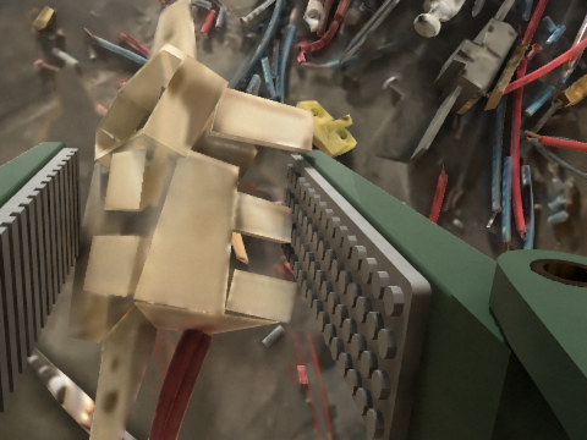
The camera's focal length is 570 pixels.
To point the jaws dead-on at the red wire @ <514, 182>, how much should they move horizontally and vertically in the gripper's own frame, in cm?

right by 15.3 cm; down by 3.1 cm

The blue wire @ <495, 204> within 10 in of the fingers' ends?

yep

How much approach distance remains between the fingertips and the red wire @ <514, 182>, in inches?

~5.1 in

